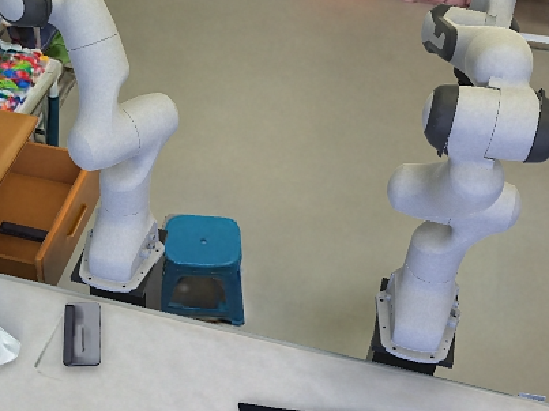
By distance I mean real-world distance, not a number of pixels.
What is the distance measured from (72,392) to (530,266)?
5.449ft

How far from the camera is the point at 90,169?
1.806 m

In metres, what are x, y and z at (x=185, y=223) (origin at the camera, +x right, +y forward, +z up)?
(-0.253, 2.566, -0.053)

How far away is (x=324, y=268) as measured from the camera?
2813 millimetres

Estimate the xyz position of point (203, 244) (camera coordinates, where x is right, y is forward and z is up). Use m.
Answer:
(-0.198, 2.517, -0.109)

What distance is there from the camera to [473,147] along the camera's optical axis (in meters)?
1.490

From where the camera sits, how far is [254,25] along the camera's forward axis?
379.2 centimetres

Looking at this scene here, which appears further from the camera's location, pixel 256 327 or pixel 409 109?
pixel 409 109

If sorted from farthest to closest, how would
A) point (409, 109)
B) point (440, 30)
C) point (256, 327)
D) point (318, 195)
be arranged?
1. point (409, 109)
2. point (318, 195)
3. point (256, 327)
4. point (440, 30)

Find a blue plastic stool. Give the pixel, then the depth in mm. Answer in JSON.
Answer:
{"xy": [218, 256], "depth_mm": 2490}

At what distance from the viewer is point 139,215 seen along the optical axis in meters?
1.977

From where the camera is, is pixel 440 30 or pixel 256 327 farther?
pixel 256 327

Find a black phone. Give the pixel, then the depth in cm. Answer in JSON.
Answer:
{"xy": [79, 315], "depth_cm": 191.4}

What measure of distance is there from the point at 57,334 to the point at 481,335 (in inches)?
52.30

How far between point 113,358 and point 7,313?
0.863ft

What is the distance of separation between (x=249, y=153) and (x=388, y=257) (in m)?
0.642

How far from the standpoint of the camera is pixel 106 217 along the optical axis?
197.4 cm

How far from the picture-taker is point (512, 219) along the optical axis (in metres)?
1.775

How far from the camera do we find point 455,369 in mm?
2584
